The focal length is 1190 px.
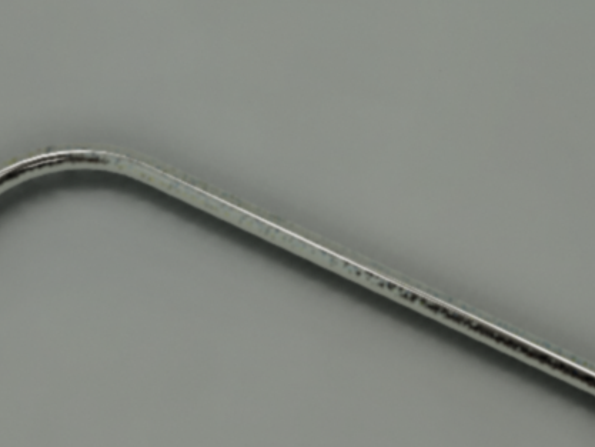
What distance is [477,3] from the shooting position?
0.740 ft

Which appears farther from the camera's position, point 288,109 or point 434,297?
point 288,109

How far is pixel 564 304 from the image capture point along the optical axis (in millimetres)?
195

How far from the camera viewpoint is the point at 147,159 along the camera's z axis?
0.201m

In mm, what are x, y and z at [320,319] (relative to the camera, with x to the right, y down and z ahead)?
(4, 16, 196)

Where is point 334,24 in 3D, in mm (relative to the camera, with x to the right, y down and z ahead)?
(7, -37, 224)

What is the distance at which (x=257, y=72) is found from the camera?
0.220 meters

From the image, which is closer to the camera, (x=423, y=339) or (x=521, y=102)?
(x=423, y=339)

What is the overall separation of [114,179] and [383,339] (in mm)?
56

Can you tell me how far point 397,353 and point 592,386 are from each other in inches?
1.24

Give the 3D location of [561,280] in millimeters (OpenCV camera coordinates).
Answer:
(44, 10, 198)

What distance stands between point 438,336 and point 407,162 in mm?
33

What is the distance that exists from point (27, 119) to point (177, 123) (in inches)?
1.07

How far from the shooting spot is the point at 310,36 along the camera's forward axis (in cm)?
22.3

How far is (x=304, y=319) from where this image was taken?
0.196 metres

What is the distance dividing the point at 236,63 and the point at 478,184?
51 millimetres

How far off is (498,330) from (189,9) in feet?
0.290

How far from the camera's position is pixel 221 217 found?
0.198 metres

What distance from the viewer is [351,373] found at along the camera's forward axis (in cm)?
19.1

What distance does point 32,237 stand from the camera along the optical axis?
20.5 centimetres
